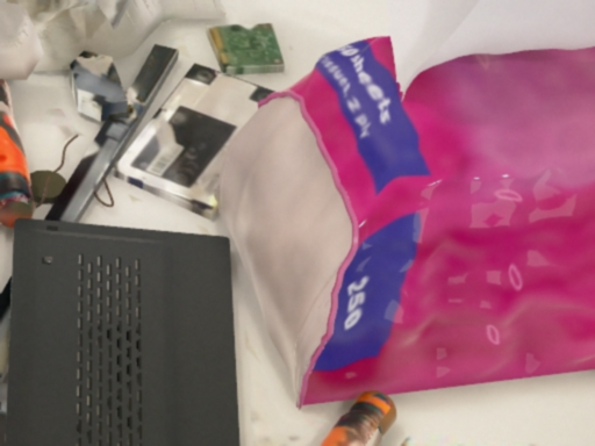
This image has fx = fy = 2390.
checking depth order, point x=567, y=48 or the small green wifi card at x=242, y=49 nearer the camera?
Point x=567, y=48
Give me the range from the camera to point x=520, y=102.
80.0cm
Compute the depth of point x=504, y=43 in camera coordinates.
78.3cm
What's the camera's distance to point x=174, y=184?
88.0cm
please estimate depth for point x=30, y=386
78.2cm
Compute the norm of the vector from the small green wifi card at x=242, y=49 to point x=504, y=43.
18.7cm
